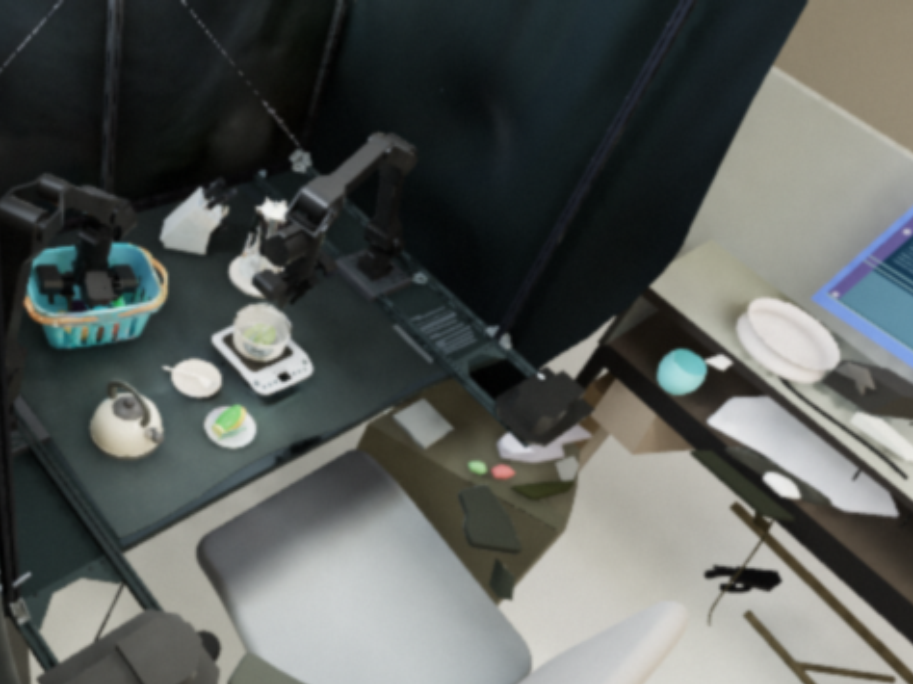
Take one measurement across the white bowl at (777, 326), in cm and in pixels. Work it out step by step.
True size: about 21.6 cm
Edge pixels: (750, 304), (822, 376)
Size in pixels = sqrt((822 - 750)^2 + (376 - 304)^2) = 102 px
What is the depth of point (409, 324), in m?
1.843
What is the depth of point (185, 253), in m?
1.823
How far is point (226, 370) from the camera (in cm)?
162.5
